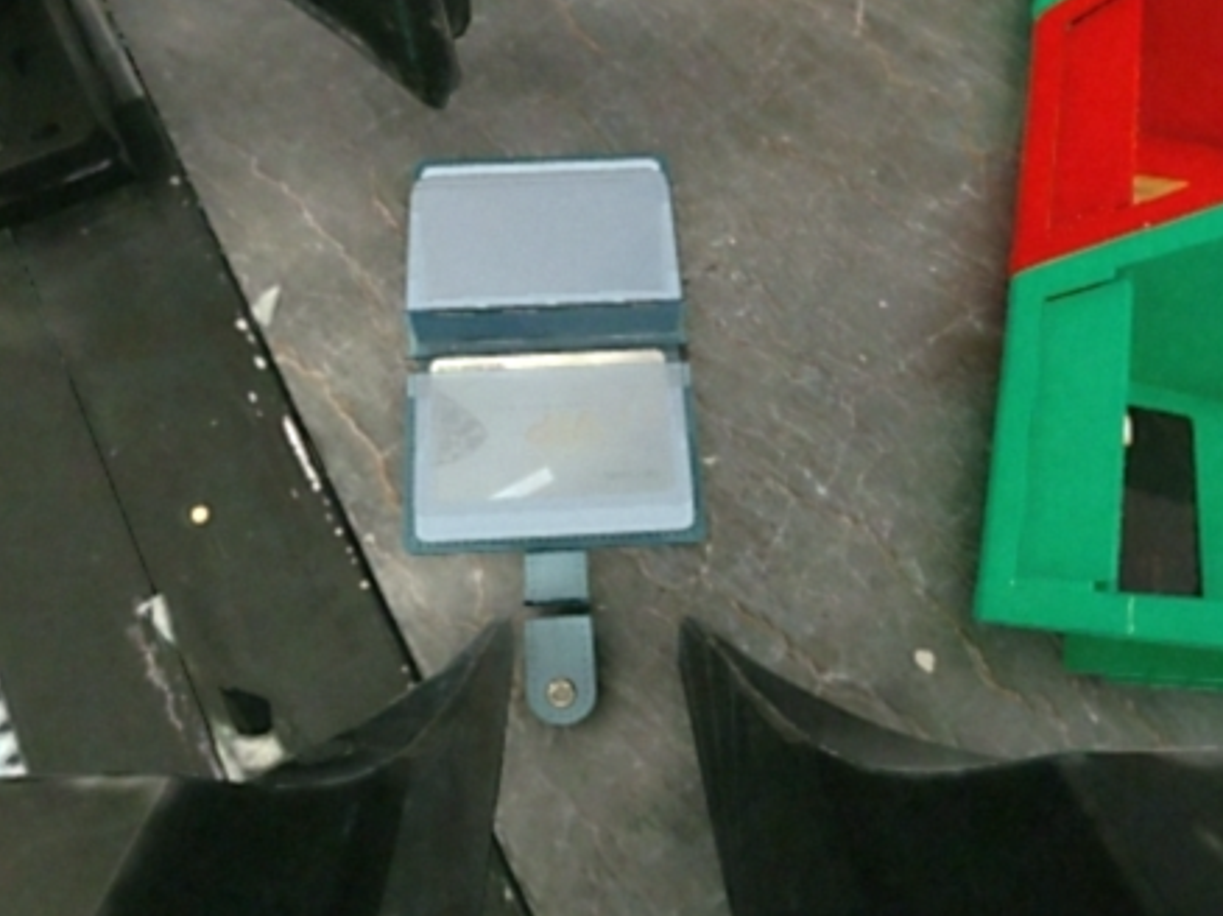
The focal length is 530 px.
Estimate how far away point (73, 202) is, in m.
0.212
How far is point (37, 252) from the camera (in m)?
0.208
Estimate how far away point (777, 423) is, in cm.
19.7
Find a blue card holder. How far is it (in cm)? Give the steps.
Position in the image: (607, 451)
Endpoints: (407, 379), (689, 379)
Apparent size = 689 - 407 = 282 px
Real size ≈ 10.3 cm
Depth = focal length * real size / apparent size = 530 * 10.3 / 282 = 19.4 cm
